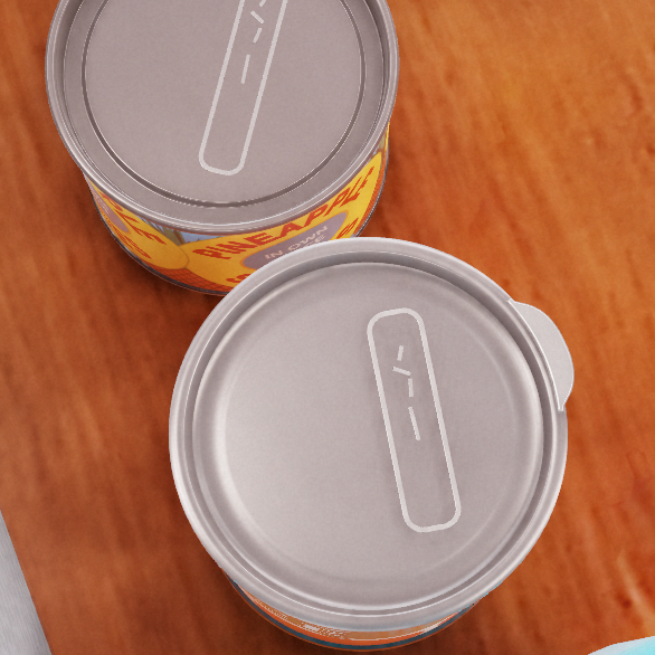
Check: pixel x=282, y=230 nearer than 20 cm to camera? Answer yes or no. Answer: no
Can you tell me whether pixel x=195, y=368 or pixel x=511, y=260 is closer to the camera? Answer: pixel x=195, y=368
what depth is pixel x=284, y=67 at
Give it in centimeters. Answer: about 36.5 cm
